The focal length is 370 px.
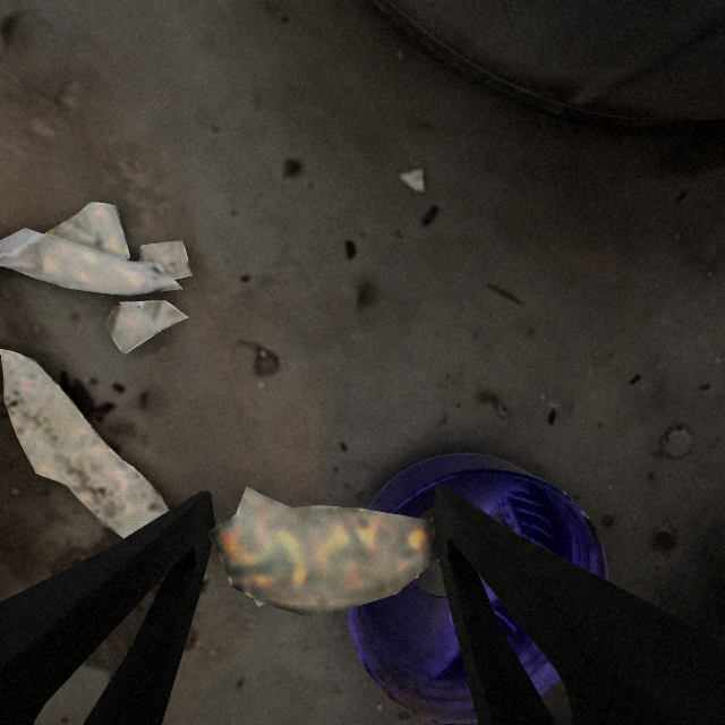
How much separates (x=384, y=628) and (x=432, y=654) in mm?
27

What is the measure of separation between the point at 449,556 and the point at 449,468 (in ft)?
0.170

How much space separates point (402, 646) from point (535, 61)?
0.803ft

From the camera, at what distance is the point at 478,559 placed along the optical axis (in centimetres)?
7.8

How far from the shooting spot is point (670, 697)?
3.8 cm

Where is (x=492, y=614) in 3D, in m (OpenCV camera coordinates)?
(0.031, 0.059, 0.087)

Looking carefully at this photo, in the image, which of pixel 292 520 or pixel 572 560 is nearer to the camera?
pixel 292 520

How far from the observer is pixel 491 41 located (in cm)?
13.0

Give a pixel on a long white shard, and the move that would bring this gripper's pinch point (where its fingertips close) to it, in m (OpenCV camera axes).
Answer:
[49, 410], offset (-0.119, -0.022, 0.044)

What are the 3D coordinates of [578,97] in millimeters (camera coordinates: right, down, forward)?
(83, -102, 143)

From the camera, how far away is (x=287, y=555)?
10.1cm

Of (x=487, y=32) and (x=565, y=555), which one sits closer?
(x=487, y=32)

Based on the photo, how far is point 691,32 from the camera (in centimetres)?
10.1

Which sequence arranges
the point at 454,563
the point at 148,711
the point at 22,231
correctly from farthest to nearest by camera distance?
the point at 22,231
the point at 454,563
the point at 148,711

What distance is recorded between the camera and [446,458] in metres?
0.161

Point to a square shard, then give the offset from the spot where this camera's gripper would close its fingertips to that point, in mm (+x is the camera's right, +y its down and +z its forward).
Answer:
[172, 250], offset (-69, -89, 46)

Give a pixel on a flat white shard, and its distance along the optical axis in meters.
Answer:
(137, 318), 0.156 meters

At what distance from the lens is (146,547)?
0.232ft

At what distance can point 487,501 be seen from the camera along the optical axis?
0.176 meters

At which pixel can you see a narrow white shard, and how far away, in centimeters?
[34,247], 14.8 centimeters

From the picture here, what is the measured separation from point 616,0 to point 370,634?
0.751ft
